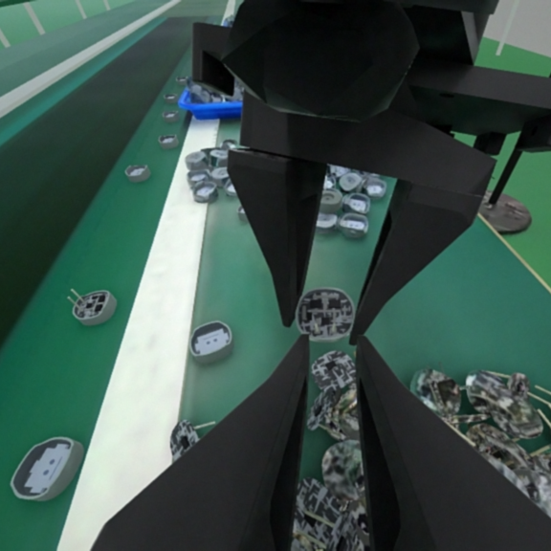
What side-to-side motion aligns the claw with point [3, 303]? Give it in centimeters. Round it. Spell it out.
left by twenty-eight centimetres
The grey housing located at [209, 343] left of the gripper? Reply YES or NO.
YES
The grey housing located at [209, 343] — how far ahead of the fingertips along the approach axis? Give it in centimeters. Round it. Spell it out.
seven centimetres
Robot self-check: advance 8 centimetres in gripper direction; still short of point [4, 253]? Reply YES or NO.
YES
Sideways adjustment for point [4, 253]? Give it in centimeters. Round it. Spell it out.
left by thirty-three centimetres
